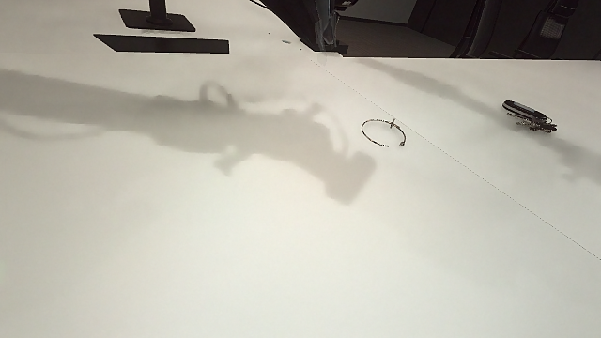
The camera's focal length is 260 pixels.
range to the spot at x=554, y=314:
0.173 metres
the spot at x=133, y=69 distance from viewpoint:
0.311 metres
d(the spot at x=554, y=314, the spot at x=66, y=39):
0.576 metres
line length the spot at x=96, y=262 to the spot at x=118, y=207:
0.038 metres
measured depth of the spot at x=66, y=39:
0.347 metres
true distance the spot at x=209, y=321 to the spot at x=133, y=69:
0.306 metres
